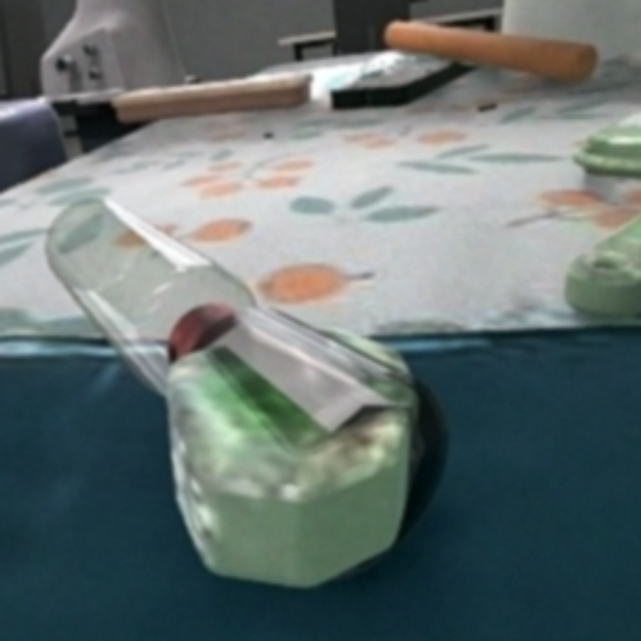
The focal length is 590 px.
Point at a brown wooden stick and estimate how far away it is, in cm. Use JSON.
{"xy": [505, 50], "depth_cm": 47.5}
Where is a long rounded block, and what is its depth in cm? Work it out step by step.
Pixel: (217, 105)
Endpoints: (116, 116), (310, 95)
Size in pixels = sqrt((310 - 116)**2 + (116 - 95)**2) = 195 px
Actual size ~ 19.3 cm
Distance from the camera = focal length * actual size / size in pixels = 590 * 19.3 / 195 = 58.4 cm
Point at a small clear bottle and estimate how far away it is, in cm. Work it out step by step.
Pixel: (118, 284)
Endpoints: (94, 324), (177, 241)
Size in pixels = sqrt((177 - 94)**2 + (324 - 241)**2) = 117 px
Actual size ~ 2.4 cm
Distance from the camera = focal length * actual size / size in pixels = 590 * 2.4 / 117 = 12.1 cm
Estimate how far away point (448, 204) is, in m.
0.204
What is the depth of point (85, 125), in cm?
79.4
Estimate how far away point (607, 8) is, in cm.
47.4
